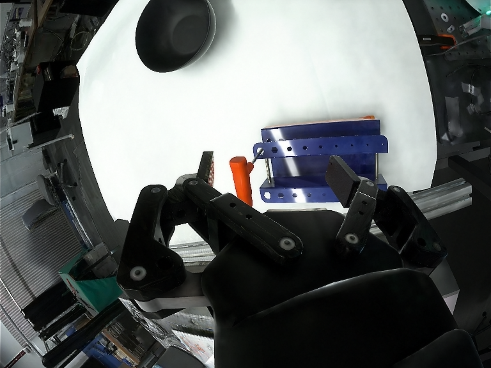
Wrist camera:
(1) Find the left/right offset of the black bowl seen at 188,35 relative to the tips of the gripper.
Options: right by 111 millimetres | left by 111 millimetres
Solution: left by 111 millimetres
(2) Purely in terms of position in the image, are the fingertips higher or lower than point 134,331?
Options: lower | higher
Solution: higher
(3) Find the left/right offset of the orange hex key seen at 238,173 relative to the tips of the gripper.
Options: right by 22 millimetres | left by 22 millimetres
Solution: left by 22 millimetres
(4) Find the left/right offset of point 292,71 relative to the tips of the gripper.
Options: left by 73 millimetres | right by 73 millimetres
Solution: right by 73 millimetres
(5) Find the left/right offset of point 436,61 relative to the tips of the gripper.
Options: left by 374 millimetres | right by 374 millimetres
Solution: right by 374 millimetres
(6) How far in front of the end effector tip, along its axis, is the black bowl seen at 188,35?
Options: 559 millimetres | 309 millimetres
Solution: 309 millimetres
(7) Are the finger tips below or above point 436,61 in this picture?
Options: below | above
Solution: below
